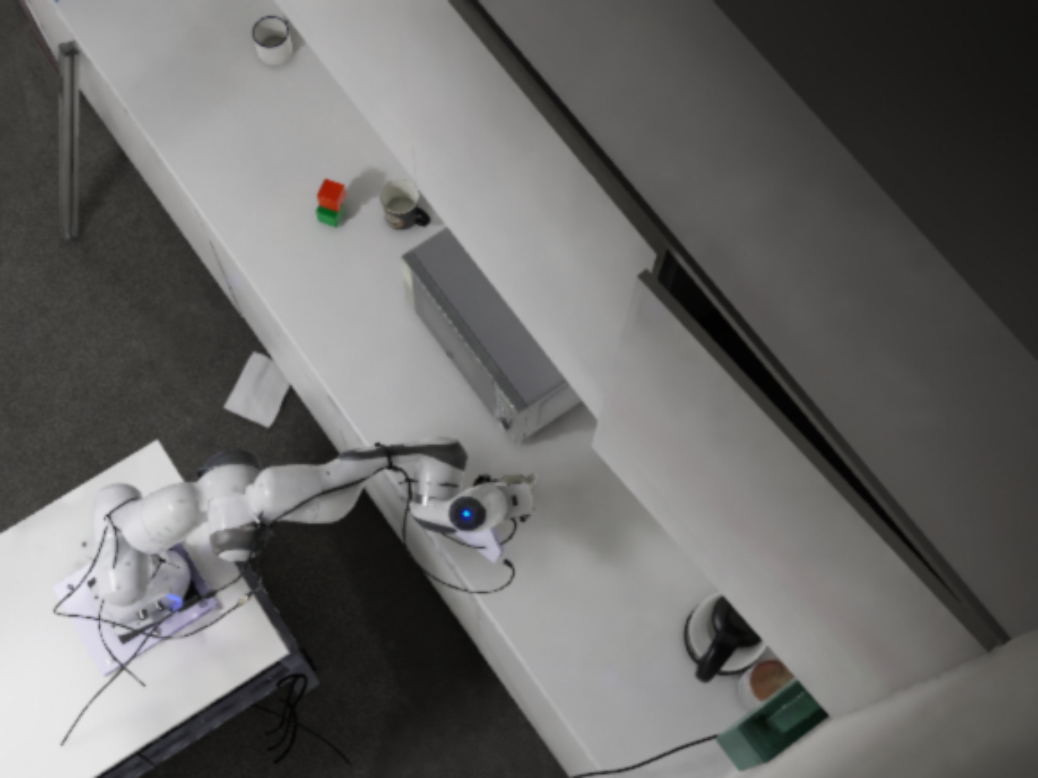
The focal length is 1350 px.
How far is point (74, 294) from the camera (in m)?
4.137
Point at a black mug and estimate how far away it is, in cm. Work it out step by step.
Position in the image: (397, 205)
Edge pixels: (402, 179), (407, 229)
Size in pixels = √((407 − 402)² + (229 − 179)²) = 50 px
Physical size ≈ 11.6 cm
Depth = focal length × physical size ÷ size in pixels = 1350 × 11.6 ÷ 50 = 313.2 cm
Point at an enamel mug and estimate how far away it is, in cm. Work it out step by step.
Position in the image: (275, 49)
Edge pixels: (273, 16), (273, 64)
Size in pixels = 64 − 16 = 48 px
Physical size ≈ 11.4 cm
Depth = focal length × physical size ÷ size in pixels = 1350 × 11.4 ÷ 48 = 320.6 cm
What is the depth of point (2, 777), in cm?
296.9
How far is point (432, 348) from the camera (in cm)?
311.1
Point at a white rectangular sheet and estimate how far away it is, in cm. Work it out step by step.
Position in the image: (260, 371)
Edge pixels: (238, 378), (281, 400)
Size in pixels = √((281 − 238)² + (400 − 378)²) = 48 px
Physical size ≈ 14.9 cm
Depth = focal length × physical size ÷ size in pixels = 1350 × 14.9 ÷ 48 = 419.1 cm
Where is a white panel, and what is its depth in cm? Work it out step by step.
Position in the image: (805, 518)
Edge pixels: (615, 360), (917, 682)
Size in pixels = √((917 − 615)² + (682 − 360)²) = 441 px
Physical size ≈ 60.3 cm
Depth = focal length × physical size ÷ size in pixels = 1350 × 60.3 ÷ 441 = 184.6 cm
